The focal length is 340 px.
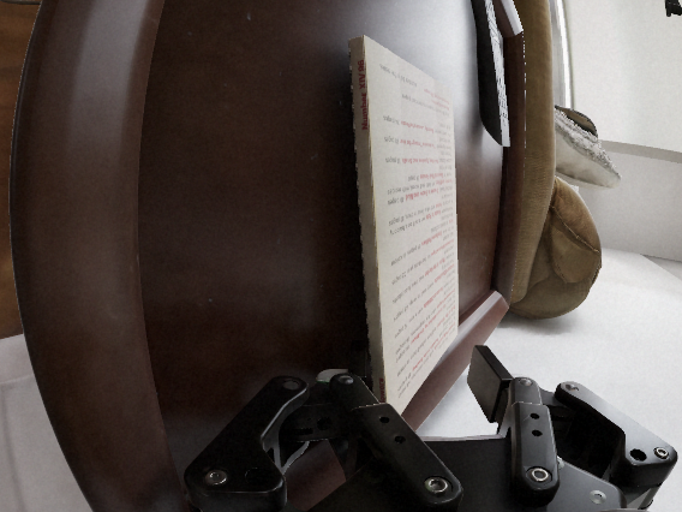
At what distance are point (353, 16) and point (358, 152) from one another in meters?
0.068

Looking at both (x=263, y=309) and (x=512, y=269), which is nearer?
(x=263, y=309)

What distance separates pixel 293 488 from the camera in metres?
0.117

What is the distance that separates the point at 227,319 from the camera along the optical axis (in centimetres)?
10.6

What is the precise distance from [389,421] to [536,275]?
2.320 ft

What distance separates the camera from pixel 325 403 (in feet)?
0.352

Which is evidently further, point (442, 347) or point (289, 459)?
point (442, 347)

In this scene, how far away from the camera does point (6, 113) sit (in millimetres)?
376

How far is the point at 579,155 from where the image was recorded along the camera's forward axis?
69.7cm

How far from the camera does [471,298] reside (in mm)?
361

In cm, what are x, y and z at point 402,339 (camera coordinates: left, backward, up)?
(-3.2, -17.1, -4.3)

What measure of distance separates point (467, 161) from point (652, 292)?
1.271 metres

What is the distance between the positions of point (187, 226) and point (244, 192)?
0.88 inches

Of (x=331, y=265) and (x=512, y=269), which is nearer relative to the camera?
(x=331, y=265)

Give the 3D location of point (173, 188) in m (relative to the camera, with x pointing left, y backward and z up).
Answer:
(0.045, -0.085, 0.018)

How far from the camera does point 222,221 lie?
0.328 ft

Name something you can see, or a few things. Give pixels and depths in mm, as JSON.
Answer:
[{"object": "sofa back cushion", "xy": [573, 227], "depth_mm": 602}, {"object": "book", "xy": [399, 168], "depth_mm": 155}, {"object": "remote", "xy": [497, 119], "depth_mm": 282}]

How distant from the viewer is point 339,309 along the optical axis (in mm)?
156
